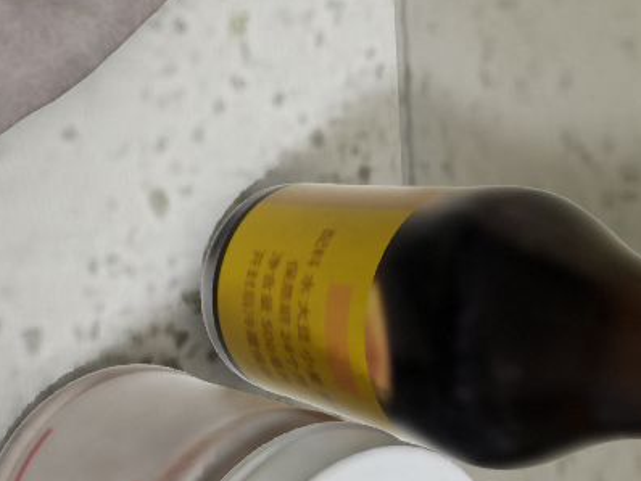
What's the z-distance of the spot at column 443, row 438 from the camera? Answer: about 30.7 centimeters
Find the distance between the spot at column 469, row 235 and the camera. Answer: about 30.1 centimeters
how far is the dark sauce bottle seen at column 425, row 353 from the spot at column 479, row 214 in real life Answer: about 3.7 centimeters
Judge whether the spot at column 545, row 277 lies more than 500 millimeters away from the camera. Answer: no
